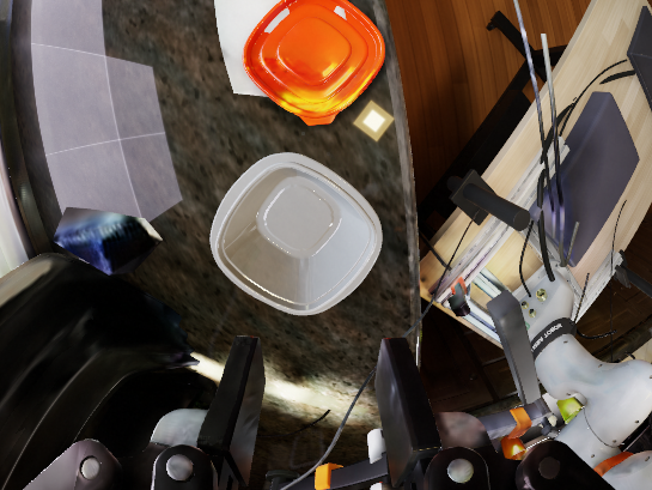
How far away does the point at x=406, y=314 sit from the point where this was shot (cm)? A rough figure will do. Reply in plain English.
The distance from the camera to the point at x=406, y=314 is 46 centimetres.
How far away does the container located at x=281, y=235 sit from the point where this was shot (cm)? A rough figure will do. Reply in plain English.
The distance from the camera to the container located at x=281, y=235 is 39 centimetres.
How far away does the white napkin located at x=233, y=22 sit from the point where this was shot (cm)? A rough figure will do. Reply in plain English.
The distance from the camera to the white napkin located at x=233, y=22 is 28 centimetres.
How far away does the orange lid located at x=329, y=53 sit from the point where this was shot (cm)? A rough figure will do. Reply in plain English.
The distance from the camera to the orange lid located at x=329, y=53 is 30 centimetres.
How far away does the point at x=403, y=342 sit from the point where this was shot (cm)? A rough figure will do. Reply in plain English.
The distance from the camera to the point at x=403, y=342 is 8 centimetres.
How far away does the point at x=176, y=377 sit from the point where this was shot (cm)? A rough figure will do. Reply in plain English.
The distance from the camera to the point at x=176, y=377 is 49 centimetres.
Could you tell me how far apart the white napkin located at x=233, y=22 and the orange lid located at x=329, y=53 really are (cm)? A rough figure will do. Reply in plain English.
Measured point to point, the white napkin located at x=233, y=22 and the orange lid located at x=329, y=53 are 13 centimetres apart.
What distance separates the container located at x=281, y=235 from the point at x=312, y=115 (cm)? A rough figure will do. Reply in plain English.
Between the container located at x=281, y=235 and the point at x=312, y=115, the distance is 16 centimetres.
